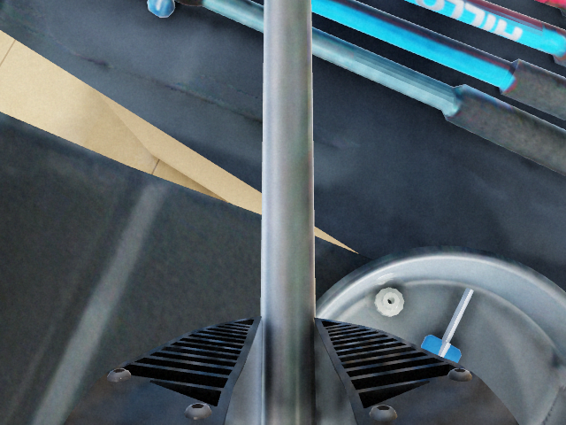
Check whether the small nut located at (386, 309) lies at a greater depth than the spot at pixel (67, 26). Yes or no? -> no
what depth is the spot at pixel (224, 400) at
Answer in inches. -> about 3.5 in
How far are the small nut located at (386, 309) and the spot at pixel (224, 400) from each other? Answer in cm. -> about 22.4 cm
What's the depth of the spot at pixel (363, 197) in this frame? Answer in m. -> about 0.425 m
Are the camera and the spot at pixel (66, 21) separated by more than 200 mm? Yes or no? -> yes
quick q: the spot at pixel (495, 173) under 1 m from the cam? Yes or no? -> yes
